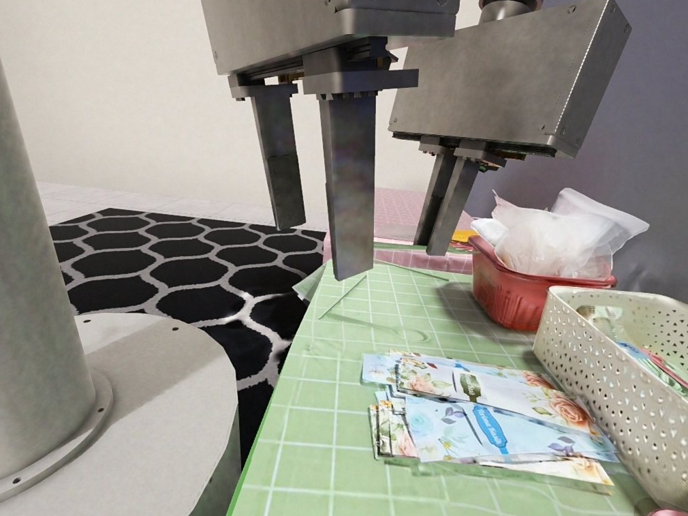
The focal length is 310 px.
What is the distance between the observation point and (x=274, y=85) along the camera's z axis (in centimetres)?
19.5

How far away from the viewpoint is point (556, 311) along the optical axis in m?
0.418

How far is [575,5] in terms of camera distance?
0.189 meters

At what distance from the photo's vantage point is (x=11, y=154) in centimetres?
27.3

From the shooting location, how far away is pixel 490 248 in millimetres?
611

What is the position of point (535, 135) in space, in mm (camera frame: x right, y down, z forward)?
(127, -81, 206)

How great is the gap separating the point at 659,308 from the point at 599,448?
0.904ft

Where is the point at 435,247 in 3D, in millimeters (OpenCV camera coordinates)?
(85, -10, 289)

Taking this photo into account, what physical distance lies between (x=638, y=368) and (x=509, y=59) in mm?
310

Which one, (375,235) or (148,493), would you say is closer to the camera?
(148,493)

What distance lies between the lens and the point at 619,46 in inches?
7.86

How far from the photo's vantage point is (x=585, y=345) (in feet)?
1.202

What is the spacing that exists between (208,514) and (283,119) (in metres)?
0.430

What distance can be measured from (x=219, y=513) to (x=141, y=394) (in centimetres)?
18.8

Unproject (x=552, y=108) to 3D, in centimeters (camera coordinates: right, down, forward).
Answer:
(13.3, -9.6, 19.8)

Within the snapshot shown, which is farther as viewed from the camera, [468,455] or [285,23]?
[468,455]

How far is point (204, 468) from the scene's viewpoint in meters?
0.357

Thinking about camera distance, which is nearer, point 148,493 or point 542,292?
point 148,493

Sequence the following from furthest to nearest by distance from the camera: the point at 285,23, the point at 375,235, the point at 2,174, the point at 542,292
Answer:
the point at 375,235 → the point at 542,292 → the point at 2,174 → the point at 285,23

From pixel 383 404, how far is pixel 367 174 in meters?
0.282

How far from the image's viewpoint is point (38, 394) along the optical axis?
322 mm

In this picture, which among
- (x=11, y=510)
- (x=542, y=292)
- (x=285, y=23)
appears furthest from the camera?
(x=542, y=292)

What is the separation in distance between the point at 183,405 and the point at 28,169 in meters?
0.326
